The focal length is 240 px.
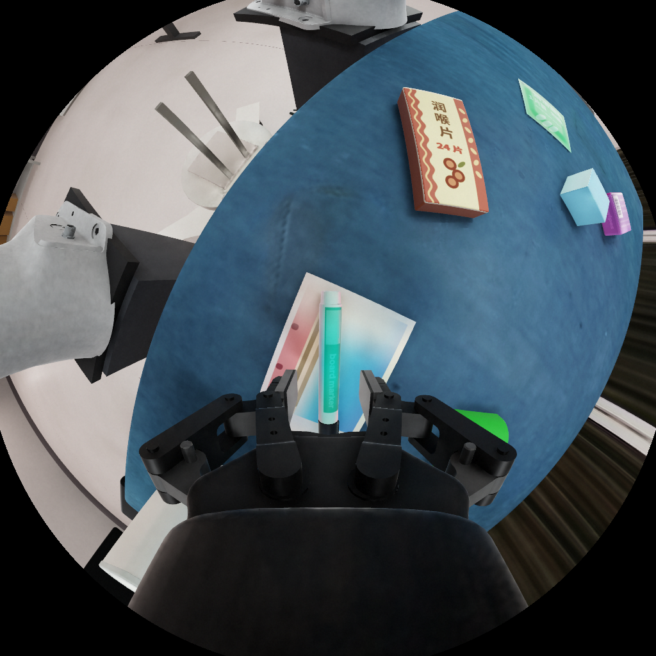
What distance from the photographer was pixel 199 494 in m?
0.047

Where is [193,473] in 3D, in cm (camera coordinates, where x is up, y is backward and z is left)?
(-5.0, -6.1, 4.6)

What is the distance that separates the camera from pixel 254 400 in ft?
0.375

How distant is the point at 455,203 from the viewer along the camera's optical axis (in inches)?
5.49

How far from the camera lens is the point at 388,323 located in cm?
17.9

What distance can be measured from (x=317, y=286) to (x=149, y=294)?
19.2cm

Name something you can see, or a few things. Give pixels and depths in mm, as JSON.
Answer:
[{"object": "teal marker", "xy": [328, 365], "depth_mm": 168}]

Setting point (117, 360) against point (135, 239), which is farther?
point (135, 239)

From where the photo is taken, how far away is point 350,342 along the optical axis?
0.597 feet

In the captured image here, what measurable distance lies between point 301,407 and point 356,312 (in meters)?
0.091

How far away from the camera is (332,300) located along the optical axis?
16.0cm

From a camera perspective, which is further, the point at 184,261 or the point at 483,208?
the point at 184,261

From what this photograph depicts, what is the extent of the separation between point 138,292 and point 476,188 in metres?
0.323

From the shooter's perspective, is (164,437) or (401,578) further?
(164,437)

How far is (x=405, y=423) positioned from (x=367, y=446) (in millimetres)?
50

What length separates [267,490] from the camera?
0.051m

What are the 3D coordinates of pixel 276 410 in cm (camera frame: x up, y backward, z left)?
(-3.2, -8.8, 2.0)

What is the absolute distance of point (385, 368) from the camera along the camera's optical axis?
7.31 inches
